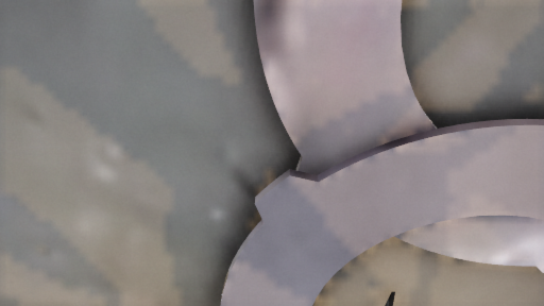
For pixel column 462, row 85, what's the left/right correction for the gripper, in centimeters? 3.1 to the right
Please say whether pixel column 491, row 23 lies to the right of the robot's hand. Yep.
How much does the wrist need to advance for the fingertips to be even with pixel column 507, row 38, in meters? 0.005
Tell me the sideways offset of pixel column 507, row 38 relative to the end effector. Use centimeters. 3.6 to the right
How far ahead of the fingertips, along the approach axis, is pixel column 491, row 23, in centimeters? 0.5
